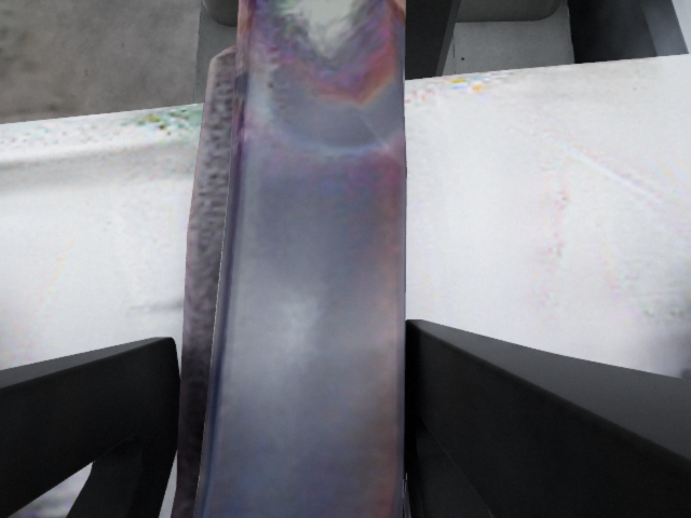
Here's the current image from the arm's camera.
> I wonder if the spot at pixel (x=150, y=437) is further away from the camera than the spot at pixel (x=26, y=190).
no
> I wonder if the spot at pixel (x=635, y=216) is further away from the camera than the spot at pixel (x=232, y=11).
no
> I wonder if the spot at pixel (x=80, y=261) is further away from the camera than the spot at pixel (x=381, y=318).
yes
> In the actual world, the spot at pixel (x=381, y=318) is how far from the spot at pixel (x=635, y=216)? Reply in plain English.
Best guess: 2.8 inches.
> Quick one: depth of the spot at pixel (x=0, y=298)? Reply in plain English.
Around 3.9 inches.
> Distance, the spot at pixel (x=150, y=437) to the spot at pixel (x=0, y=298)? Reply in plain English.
About 2.3 inches.
